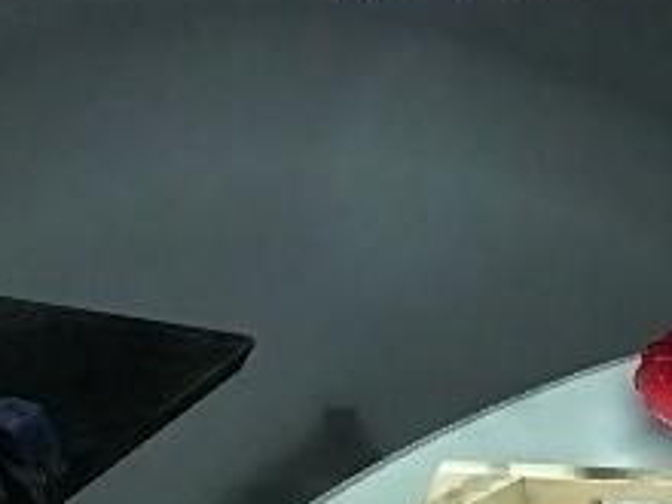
<question>Distance of pixel (245,193) from camera < 0.67 metres? Yes or no?</question>
<answer>no</answer>
<question>Tell me whether pixel (77,389) is closer to the camera than pixel (533,7). Yes or no?</question>
<answer>yes</answer>
<question>closest to cam between pixel (642,435) and pixel (53,374)? Reply in plain English.</question>
<answer>It's pixel (642,435).</answer>
<question>Could you estimate how far pixel (273,471) is from the camera in meters? Reply in plain English.</question>
<answer>It's about 1.80 metres away.</answer>
<question>what is distance of pixel (539,215) to the camera
Answer in meters. Reply in plain English.</question>
<answer>Maybe 1.69 metres.</answer>
<question>Next, the distance between pixel (245,193) and pixel (53,374). Answer in meters. Reply in plain English.</question>
<answer>Just about 0.96 metres.</answer>
